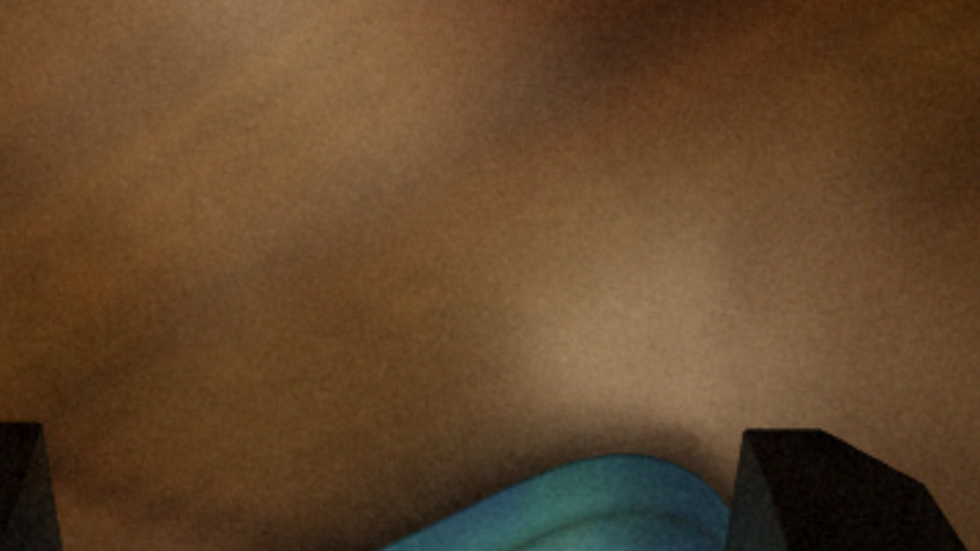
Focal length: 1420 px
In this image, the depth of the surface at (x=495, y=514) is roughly 13 centimetres.
